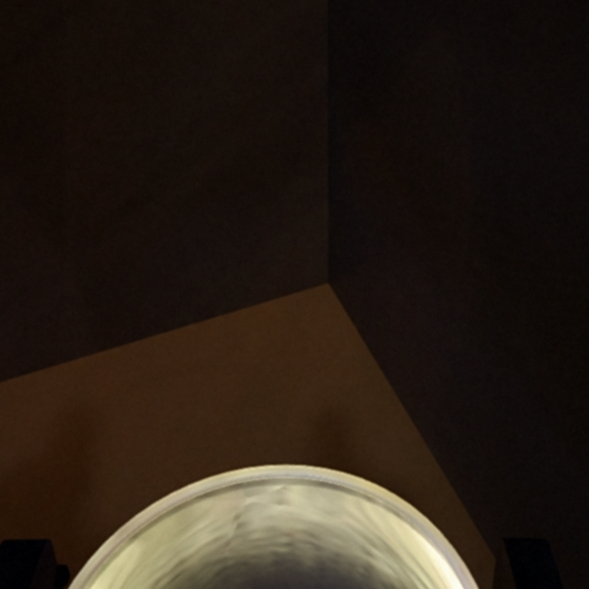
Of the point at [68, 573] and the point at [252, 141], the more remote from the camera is the point at [252, 141].
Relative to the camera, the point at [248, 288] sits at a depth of 0.292 m.
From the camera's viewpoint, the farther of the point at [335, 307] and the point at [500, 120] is the point at [335, 307].
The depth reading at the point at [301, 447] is 0.252 m.
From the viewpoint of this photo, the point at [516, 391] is 0.179 m away.
